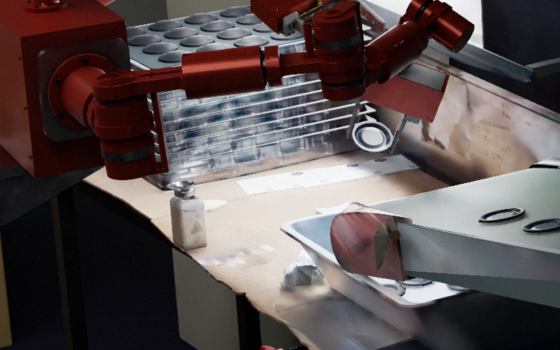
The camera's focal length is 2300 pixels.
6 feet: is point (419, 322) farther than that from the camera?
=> Yes.
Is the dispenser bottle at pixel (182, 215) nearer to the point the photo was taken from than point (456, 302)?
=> No.
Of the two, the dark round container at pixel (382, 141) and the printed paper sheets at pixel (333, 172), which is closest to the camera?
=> The dark round container.
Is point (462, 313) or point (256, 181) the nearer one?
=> Point (462, 313).
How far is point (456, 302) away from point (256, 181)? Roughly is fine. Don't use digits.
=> Three feet.
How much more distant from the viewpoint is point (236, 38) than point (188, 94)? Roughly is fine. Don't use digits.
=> Four feet.
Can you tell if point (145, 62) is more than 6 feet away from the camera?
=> Yes.
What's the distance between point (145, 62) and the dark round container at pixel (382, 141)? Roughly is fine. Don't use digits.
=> Two feet.
